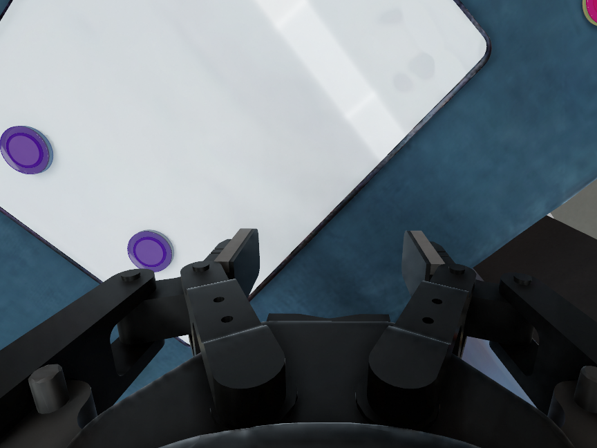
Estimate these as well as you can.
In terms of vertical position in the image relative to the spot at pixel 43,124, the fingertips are further down.
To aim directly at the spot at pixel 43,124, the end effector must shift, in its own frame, up.
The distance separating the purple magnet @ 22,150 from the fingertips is 216mm.
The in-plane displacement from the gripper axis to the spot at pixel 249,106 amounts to 52mm to the left and 61mm up.
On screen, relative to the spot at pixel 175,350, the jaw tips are higher.
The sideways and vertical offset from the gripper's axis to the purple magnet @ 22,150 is 196mm to the left and 35mm up.
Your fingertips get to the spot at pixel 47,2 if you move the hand 166mm to the left, 119mm up and 93mm forward.
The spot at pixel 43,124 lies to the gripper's left.
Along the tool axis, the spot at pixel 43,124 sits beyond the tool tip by 92mm.
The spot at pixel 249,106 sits 221mm from the camera.
